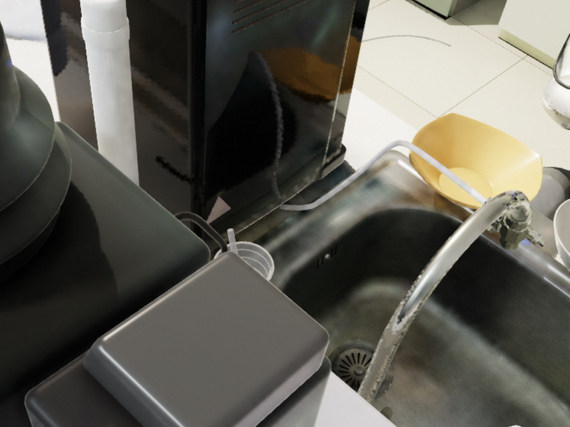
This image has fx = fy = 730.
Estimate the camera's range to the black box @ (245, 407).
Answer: 33.8 cm
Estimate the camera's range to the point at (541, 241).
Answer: 67.7 cm
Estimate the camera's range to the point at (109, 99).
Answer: 71.8 cm
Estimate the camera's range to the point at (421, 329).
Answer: 114.9 cm
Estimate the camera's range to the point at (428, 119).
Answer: 252.6 cm
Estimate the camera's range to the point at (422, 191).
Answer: 107.9 cm
